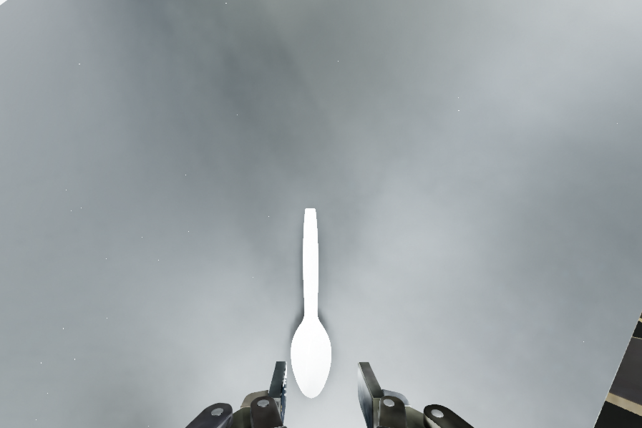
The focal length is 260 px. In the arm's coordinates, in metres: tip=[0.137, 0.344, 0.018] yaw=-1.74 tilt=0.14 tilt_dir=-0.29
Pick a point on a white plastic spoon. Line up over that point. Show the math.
White plastic spoon: pixel (312, 343)
Where the gripper would land: (318, 356)
Gap right in the image ≈ -0.005 m
Gap up in the image ≈ 0.008 m
Image right, in the arm's axes = (cos(yaw), sin(yaw)) = (cos(-1.74), sin(-1.74)) = (-0.168, -0.986)
Image up, in the arm's axes = (-sin(yaw), cos(yaw)) = (0.986, -0.168)
Move = gap right × image right + gap up × image up = -0.005 × (-0.168, -0.986) + 0.008 × (0.986, -0.168) = (0.009, 0.004) m
Target = tip + move = (0.137, 0.344) + (0.009, 0.004) = (0.146, 0.348) m
Length of the move = √(0.009² + 0.004²) = 0.010 m
Lined up already (within 0.02 m)? 0.010 < 0.02, so yes
